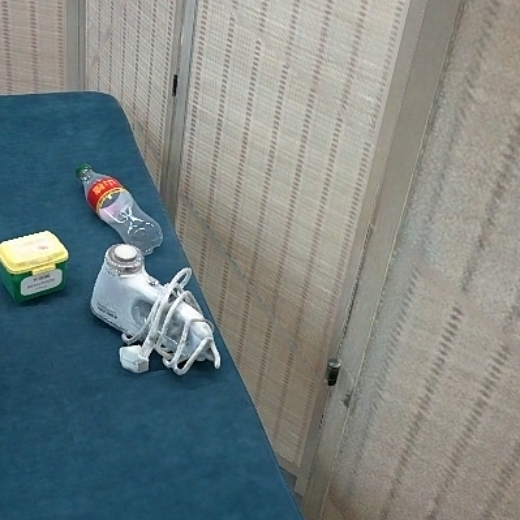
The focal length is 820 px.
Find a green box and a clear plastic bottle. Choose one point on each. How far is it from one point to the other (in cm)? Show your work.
Green box: pixel (25, 287), depth ≈ 119.3 cm
Clear plastic bottle: pixel (142, 230), depth ≈ 130.8 cm
Difference across the image ≈ 16.5 cm
Depth difference = 130.8 - 119.3 = 11.5 cm
Distance = sqrt(difference across the image^2 + depth difference^2) = sqrt(16.5^2 + 11.5^2) = 20.1 cm
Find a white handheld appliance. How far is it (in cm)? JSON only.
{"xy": [149, 305], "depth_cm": 118.2}
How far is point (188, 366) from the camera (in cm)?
111.0
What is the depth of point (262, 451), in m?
1.054
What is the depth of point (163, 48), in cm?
164.6
